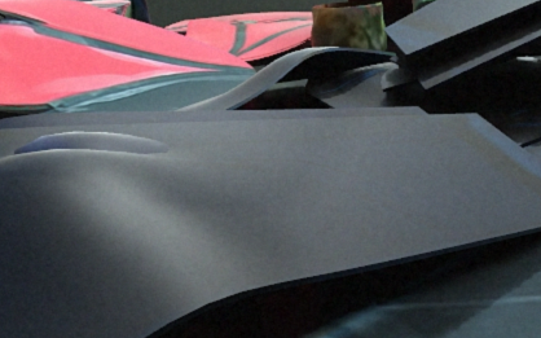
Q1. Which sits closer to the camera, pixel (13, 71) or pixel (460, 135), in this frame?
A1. Pixel (460, 135).

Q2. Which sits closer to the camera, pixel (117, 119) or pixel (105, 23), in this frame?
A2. Pixel (117, 119).

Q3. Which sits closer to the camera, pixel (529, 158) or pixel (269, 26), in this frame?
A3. Pixel (529, 158).

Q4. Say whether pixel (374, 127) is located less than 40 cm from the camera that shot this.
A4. Yes.

